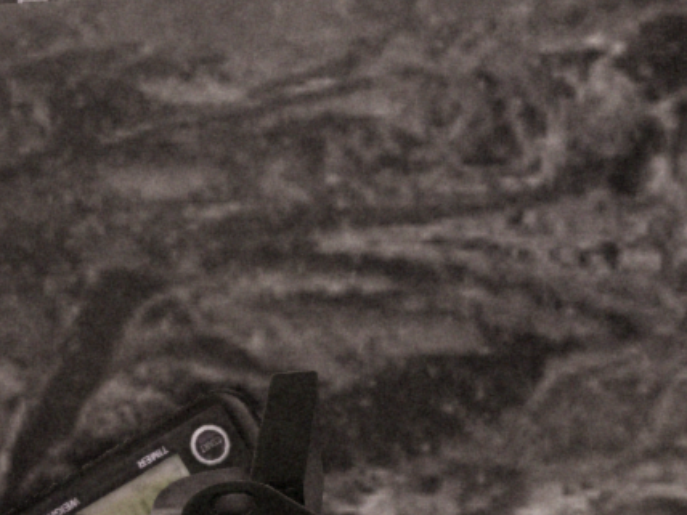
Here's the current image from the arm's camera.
TCP correction for the spot at 247,450 (millimetres; use signs: + is left and down):
[+84, +113]
TCP correction for the spot at 190,469 (millimetres; count left and down as positive):
[+107, +121]
TCP correction for the spot at 148,501 (millimetres; use signs: + is left and down):
[+123, +134]
